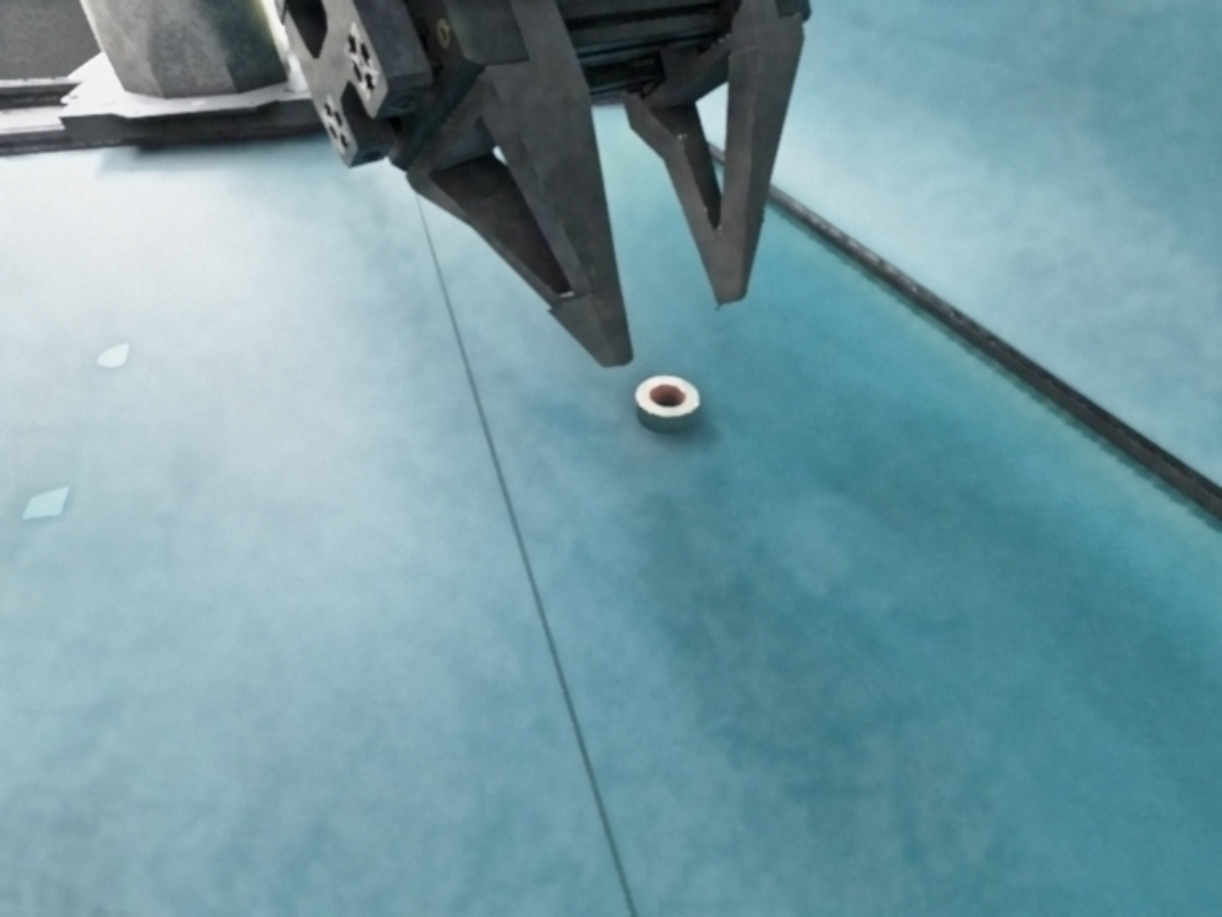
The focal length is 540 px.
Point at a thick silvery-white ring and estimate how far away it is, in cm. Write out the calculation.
Position in the image: (656, 414)
Edges: (636, 405), (696, 405)
Size in pixels = 696 - 636 = 60 px
Physical size ≈ 2.4 cm
Depth = focal length * physical size / size in pixels = 540 * 2.4 / 60 = 21.6 cm
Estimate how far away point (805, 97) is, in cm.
35.0
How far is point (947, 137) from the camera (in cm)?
27.0
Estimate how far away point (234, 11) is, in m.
0.424
